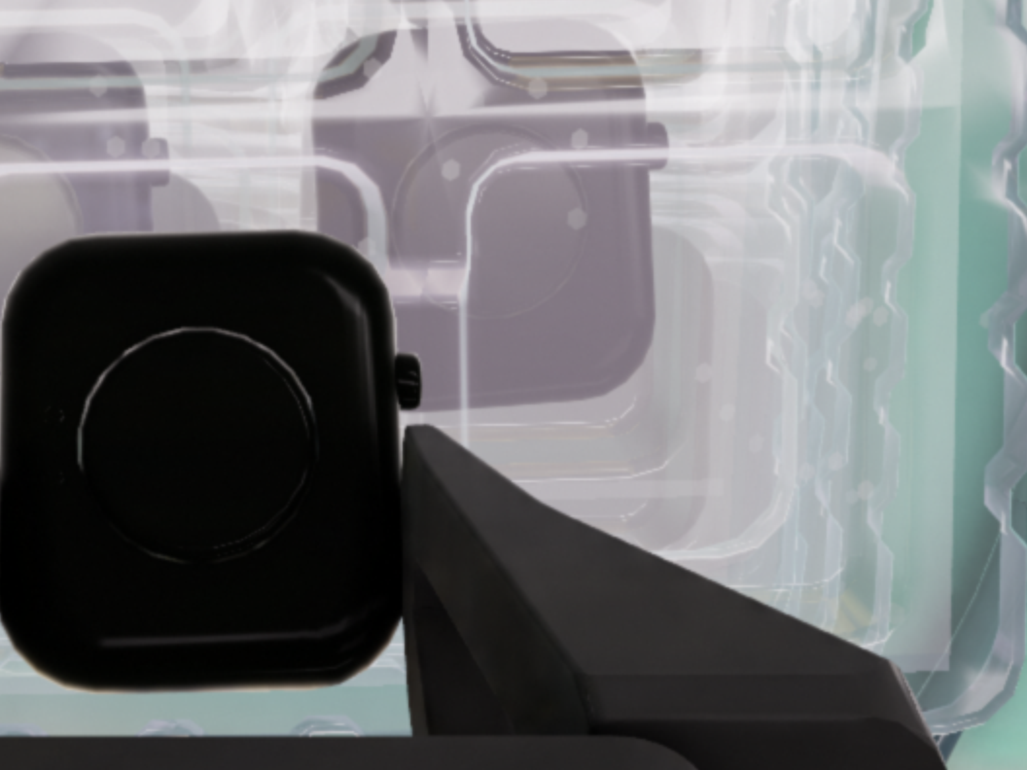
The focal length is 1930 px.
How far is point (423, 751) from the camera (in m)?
0.10
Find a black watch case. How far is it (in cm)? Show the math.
Pixel: (185, 557)
Edges: (210, 231), (210, 692)
Apparent size = 692 - 231 = 461 px
Real size ≈ 4.4 cm
Depth = focal length · real size / apparent size = 1930 · 4.4 / 461 = 18.4 cm
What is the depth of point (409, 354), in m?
0.19
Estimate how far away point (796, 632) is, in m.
0.12
